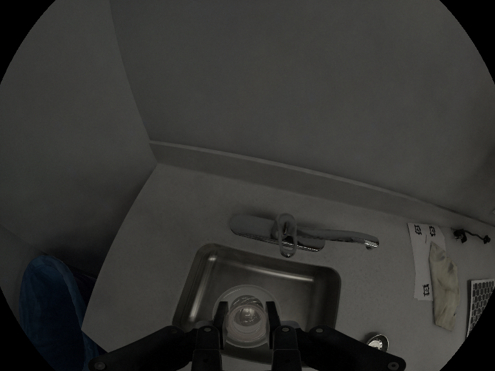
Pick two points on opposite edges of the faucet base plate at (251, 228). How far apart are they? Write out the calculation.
True size ≈ 10.8 cm
Edge pixels: (230, 222), (271, 231)
Size in the image = sqrt((271 - 230)^2 + (231 - 222)^2) = 42 px
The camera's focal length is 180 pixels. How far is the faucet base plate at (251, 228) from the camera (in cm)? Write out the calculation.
Distance = focal length * true size / size in the image = 180 * 10.8 / 42 = 46.3 cm
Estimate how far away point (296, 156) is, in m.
0.443
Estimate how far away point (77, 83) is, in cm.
26.8
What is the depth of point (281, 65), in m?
0.277
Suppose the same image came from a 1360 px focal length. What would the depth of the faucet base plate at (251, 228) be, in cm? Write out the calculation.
Distance = focal length * true size / size in the image = 1360 * 10.8 / 42 = 349.7 cm
